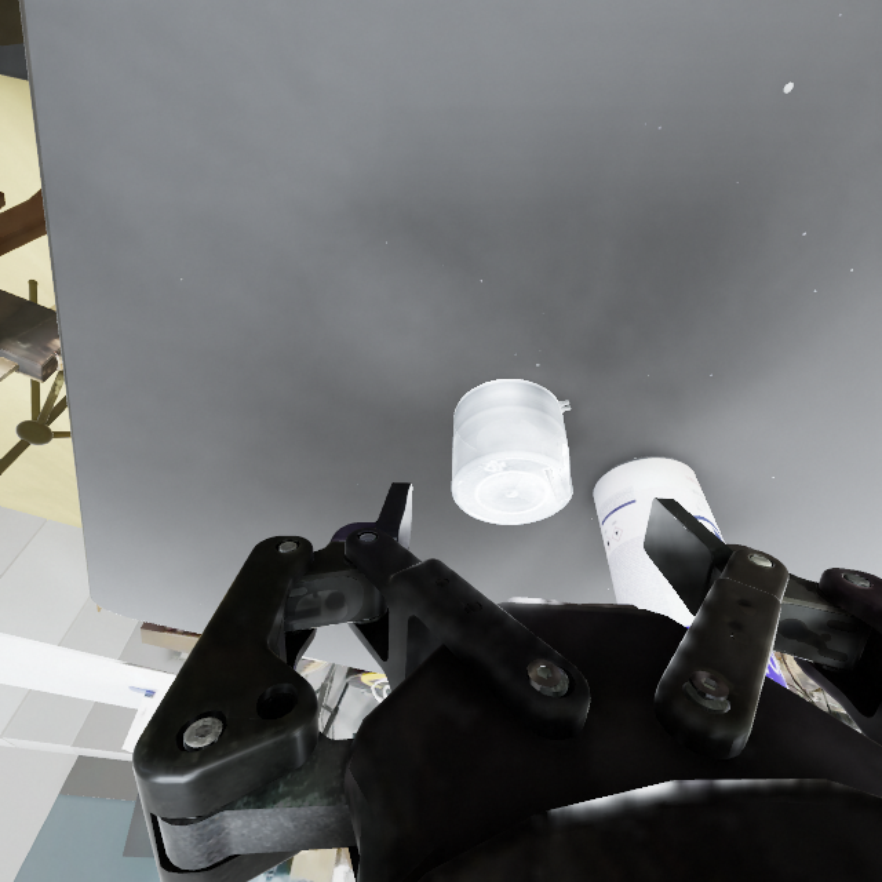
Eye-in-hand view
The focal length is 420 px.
1. Edge to edge, how wide is the clear cylindrical container at (511, 434)?
~0.059 m
